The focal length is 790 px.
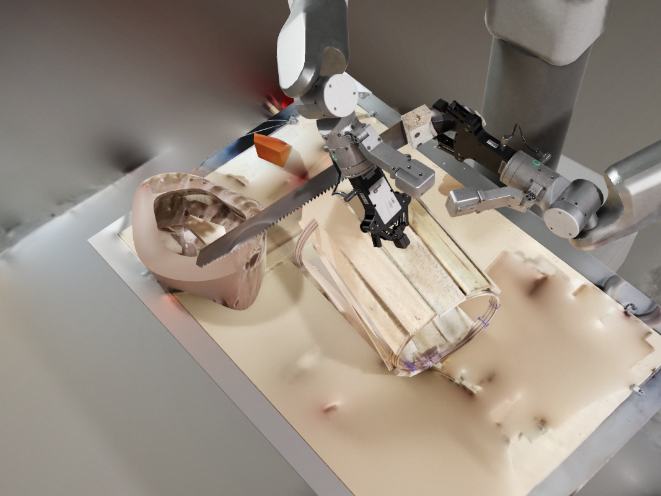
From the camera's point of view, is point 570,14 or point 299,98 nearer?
point 299,98

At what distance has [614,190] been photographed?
1.17 metres

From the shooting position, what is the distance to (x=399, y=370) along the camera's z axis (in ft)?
4.08

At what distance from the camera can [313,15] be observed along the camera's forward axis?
1098 mm

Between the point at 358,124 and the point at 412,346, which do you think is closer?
the point at 358,124

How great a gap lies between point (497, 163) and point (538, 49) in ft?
0.71

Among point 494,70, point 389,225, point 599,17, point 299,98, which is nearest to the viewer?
point 299,98

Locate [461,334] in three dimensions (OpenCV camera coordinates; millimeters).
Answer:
(220, 146, 1328)

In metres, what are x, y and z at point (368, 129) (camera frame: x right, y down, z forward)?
(0.052, -0.162, 1.081)

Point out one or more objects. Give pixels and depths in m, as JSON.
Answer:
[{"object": "pruning saw", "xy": [249, 225], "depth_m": 1.235}]

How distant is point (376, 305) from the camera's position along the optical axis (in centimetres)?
120.6

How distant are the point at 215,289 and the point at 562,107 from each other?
701mm

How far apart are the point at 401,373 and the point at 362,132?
401 millimetres

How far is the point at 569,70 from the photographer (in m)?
1.34

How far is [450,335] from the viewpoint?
1.34 m

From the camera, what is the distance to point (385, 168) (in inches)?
42.16

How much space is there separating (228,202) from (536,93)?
58.8 cm

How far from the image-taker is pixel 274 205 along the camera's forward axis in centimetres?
123.0
